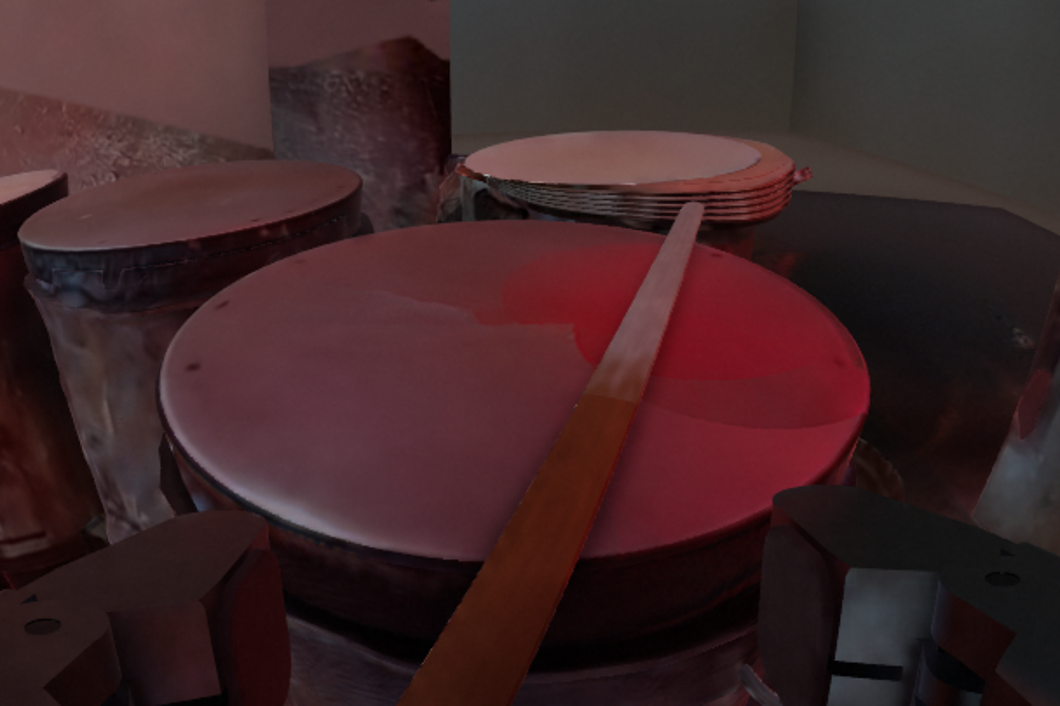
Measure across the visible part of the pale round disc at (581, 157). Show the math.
True span ≈ 38.2 cm
Opposite edges: (467, 157), (761, 157)
Apparent span = 761 - 467 = 294 px
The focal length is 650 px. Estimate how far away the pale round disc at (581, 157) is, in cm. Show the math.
Distance from the camera = focal length * true span / apparent span = 650 * 38.2 / 294 = 84.5 cm
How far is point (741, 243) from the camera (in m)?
0.783
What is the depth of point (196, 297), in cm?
49.7
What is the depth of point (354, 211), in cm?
64.2
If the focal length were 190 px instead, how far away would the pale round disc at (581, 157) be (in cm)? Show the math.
Distance from the camera = focal length * true span / apparent span = 190 * 38.2 / 294 = 24.7 cm
